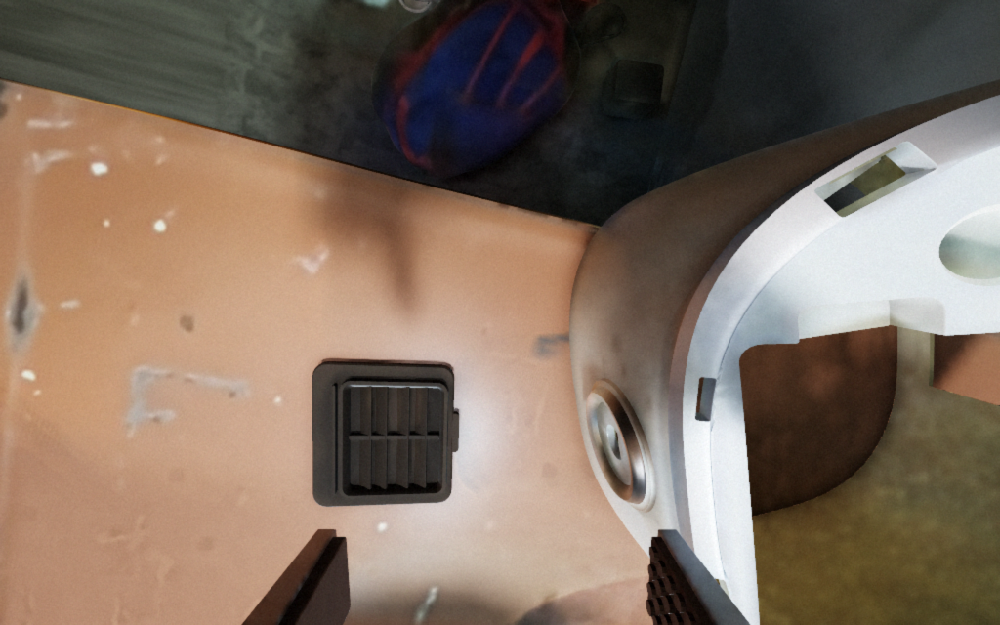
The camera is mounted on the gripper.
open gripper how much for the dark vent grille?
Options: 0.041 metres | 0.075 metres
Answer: 0.075 metres
